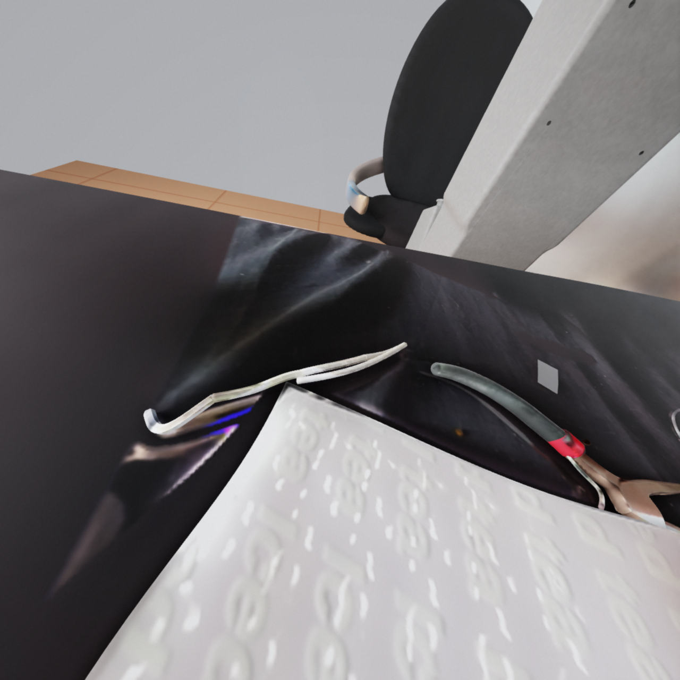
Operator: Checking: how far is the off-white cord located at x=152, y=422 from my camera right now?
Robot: 62mm
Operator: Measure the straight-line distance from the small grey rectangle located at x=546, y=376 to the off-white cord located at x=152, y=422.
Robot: 183mm
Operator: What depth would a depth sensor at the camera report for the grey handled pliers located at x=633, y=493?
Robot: 77mm
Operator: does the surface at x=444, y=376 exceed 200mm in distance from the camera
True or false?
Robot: false
